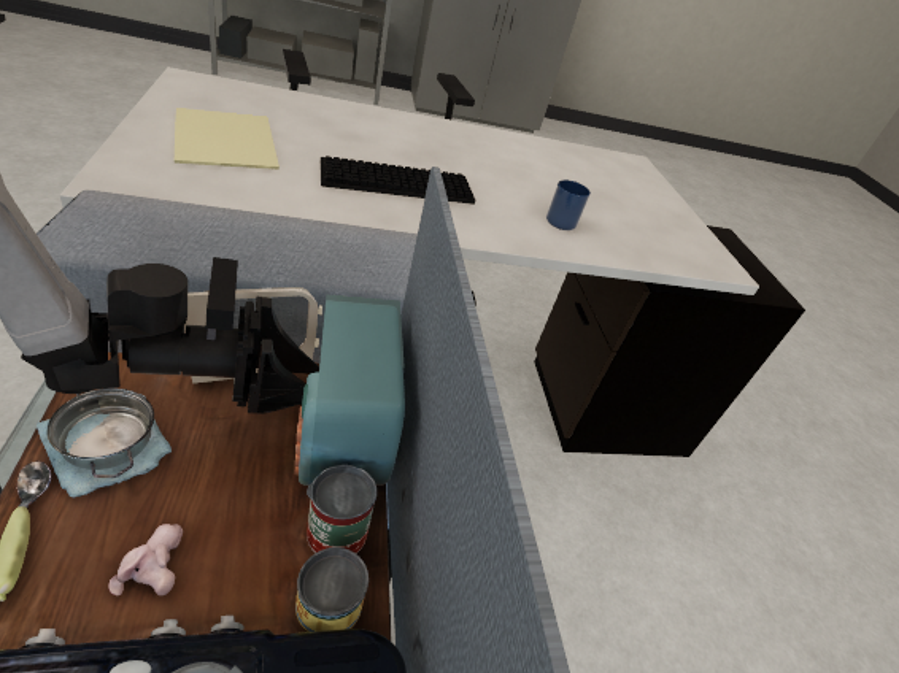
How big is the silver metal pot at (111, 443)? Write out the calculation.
Real size ≈ 10.1 cm
Edges: (62, 404), (142, 450)
Size in pixels = √((142 - 62)² + (450 - 404)²) = 92 px
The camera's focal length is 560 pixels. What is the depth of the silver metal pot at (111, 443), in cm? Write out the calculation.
Depth = focal length × real size / size in pixels = 560 × 10.1 / 92 = 61.5 cm
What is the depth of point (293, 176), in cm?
124.4
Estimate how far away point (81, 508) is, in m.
0.581
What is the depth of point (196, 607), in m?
0.536
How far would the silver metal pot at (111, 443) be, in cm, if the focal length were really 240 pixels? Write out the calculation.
Depth = focal length × real size / size in pixels = 240 × 10.1 / 92 = 26.3 cm
